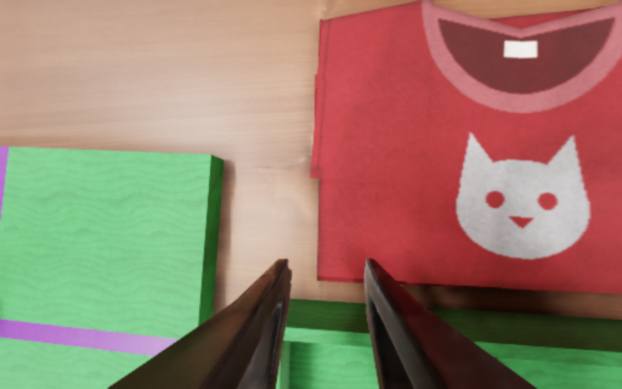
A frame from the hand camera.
### how far sideways is the spot at column 357, row 179 from the tool tip
right: 2.3 cm

### sideways move needed to align with the spot at column 389, row 182?
right: 4.6 cm

### Which side of the fingers is the spot at column 107, row 201 on, and how far over?
left: 17.1 cm

### Along the tool's pointing axis, how far past the tip is the spot at column 357, row 179?
7.9 cm

### How far does the spot at column 107, row 201 lie from the point of view of this shot?
16.2 cm

### remaining end effector advance to the spot at column 389, row 182?
7.8 cm

